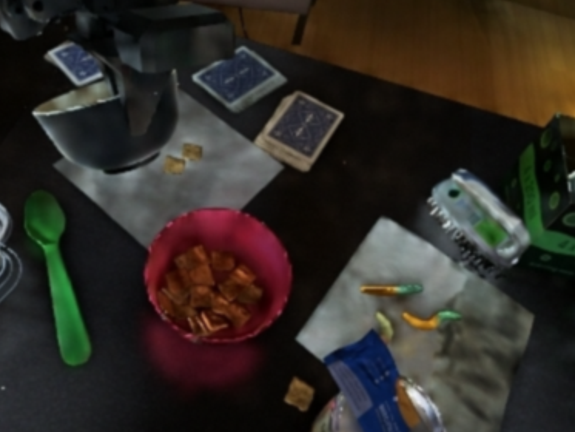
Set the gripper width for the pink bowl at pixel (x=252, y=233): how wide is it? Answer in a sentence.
It's about 12.0 cm across.
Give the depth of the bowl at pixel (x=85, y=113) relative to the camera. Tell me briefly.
Looks like 40.4 cm.
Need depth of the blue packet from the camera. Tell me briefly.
40.7 cm, roughly.
